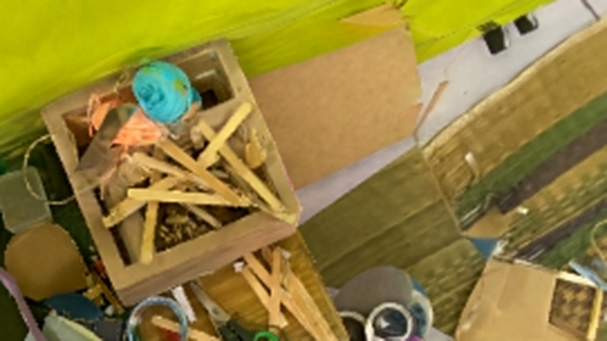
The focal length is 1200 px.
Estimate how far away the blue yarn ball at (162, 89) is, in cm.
112.7
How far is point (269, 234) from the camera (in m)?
1.17
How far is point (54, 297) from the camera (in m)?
1.20
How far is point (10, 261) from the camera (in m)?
1.20
